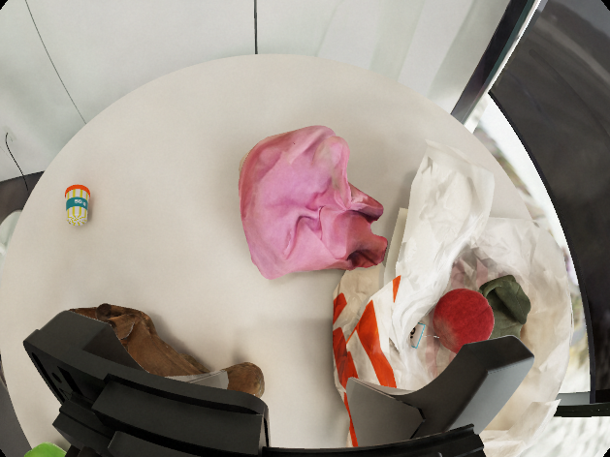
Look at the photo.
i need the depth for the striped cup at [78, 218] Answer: 0.271m
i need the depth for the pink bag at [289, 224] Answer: 0.218m
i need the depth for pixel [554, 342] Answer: 0.224m
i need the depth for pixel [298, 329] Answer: 0.265m
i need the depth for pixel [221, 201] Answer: 0.326m
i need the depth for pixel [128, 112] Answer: 0.400m
